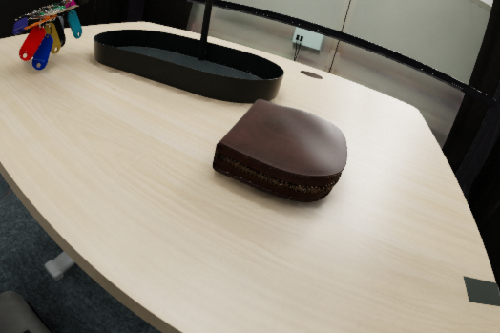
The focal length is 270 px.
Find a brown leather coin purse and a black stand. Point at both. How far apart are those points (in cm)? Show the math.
Brown leather coin purse: pixel (317, 163), depth ≈ 16.8 cm
Black stand: pixel (201, 59), depth ≈ 43.2 cm
Difference across the image ≈ 18.2 cm
Depth difference = 43.2 - 16.8 = 26.4 cm
Straight-line distance = sqrt(difference across the image^2 + depth difference^2) = sqrt(18.2^2 + 26.4^2) = 32.1 cm
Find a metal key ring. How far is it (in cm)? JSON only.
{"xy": [45, 42], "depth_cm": 27.0}
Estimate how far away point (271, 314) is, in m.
0.100
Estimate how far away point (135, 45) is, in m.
0.445
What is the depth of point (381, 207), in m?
0.185
